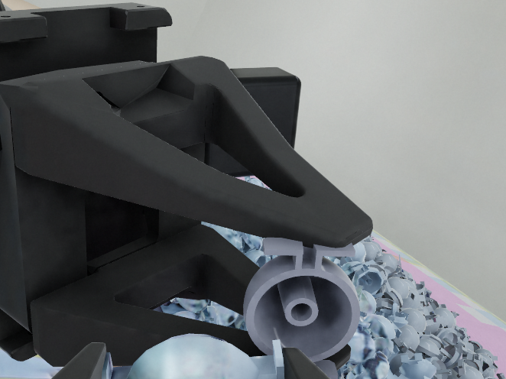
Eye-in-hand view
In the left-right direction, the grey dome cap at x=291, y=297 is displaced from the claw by 2.1cm right.
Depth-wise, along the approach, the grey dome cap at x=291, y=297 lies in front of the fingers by 1.8cm.
